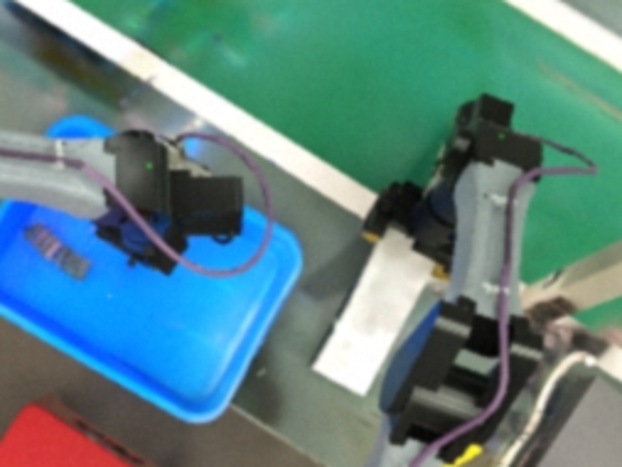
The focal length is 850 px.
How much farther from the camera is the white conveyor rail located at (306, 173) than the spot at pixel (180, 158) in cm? 19.8 cm
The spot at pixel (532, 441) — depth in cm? 110.0 cm
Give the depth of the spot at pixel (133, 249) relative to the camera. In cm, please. 89.4 cm
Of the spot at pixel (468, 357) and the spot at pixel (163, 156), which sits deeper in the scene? the spot at pixel (468, 357)
